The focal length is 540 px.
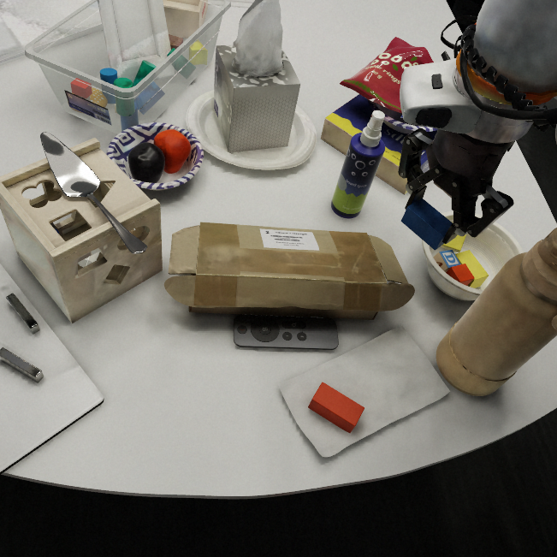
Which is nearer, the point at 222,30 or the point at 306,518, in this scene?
the point at 222,30

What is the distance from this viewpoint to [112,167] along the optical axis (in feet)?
2.239

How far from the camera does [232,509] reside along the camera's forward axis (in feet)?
4.359

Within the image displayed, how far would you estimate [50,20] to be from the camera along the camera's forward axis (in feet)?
3.430

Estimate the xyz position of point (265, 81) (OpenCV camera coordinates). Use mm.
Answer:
(-20, -307, 831)

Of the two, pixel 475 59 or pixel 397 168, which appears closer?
pixel 475 59

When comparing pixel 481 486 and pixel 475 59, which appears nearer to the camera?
pixel 475 59

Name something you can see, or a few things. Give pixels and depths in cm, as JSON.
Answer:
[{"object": "gray tissue box", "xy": [258, 119], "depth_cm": 87.3}, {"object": "brown cardboard box", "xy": [216, 267], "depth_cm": 68.3}, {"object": "dark grey remote control", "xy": [249, 334], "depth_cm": 71.5}, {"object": "white napkin", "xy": [369, 388], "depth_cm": 70.2}, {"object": "clear plastic bin", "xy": [75, 40], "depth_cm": 89.7}, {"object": "long blue block", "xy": [424, 228], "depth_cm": 67.0}]

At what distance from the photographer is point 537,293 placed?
562 mm

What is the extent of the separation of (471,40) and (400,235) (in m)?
0.431

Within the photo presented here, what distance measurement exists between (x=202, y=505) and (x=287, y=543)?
0.729 ft

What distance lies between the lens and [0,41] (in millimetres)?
990

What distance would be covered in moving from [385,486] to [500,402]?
78.7cm

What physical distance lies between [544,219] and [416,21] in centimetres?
62.5

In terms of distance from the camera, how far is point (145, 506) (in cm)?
130.4

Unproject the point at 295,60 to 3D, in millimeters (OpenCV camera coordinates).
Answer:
(36, -454, 1108)

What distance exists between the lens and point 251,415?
2.171 ft

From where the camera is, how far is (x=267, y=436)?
65.0 centimetres
